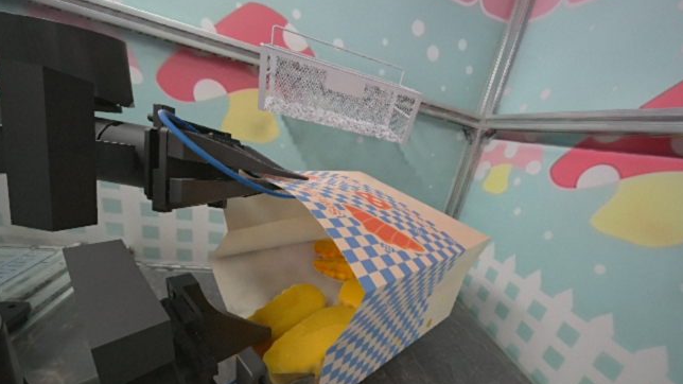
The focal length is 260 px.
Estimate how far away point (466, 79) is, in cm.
59.4
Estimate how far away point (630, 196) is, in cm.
37.1
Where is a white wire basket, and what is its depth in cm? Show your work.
Pixel: (351, 87)
Endpoints: (260, 65), (415, 116)
Span in the image = sqrt((415 - 260)**2 + (116 - 65)**2) = 163 px
True span ~ 24.3 cm
Distance from the camera = focal length * true span / span in the image = 260 * 24.3 / 163 = 38.8 cm
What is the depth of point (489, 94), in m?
0.602
